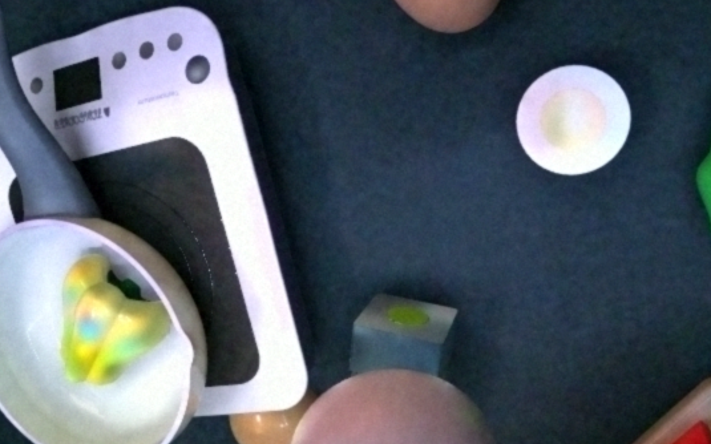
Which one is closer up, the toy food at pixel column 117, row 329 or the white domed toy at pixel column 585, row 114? The white domed toy
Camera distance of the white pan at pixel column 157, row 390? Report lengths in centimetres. 29.6 cm
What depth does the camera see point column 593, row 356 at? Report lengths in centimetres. 26.5 cm
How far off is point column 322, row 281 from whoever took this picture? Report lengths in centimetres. 29.7 cm
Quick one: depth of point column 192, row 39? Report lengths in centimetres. 25.8 cm
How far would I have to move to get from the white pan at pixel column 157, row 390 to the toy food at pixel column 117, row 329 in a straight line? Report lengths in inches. 1.8 in
